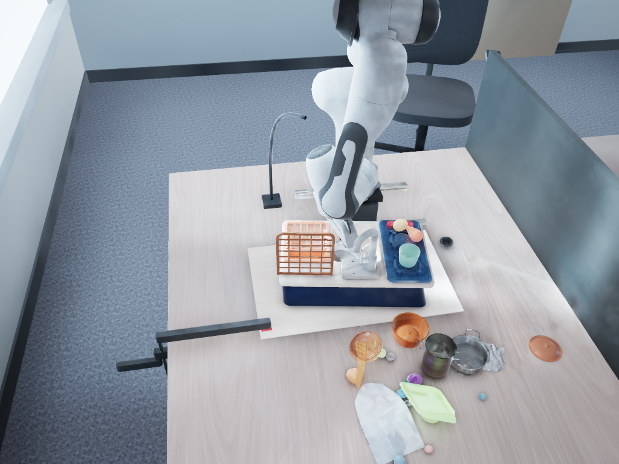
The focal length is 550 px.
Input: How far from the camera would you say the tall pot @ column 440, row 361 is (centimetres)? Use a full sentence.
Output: The tall pot @ column 440, row 361 is at a depth of 125 centimeters.
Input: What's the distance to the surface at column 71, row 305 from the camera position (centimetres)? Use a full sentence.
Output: In camera coordinates, the surface at column 71, row 305 has a depth of 239 centimeters.
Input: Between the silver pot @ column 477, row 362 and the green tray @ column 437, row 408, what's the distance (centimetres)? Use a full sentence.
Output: A string stretched from the silver pot @ column 477, row 362 to the green tray @ column 437, row 408 would measure 19 centimeters.
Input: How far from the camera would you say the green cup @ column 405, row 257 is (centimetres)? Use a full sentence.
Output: Relative to the camera, the green cup @ column 405, row 257 sits at a depth of 138 centimeters.
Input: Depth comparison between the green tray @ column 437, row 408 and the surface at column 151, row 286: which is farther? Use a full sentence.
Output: In terms of distance to the camera, between the green tray @ column 437, row 408 and the surface at column 151, row 286 the larger belongs to the surface at column 151, row 286.
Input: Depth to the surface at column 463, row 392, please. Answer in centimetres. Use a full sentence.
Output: The distance between the lens and the surface at column 463, row 392 is 128 centimeters.
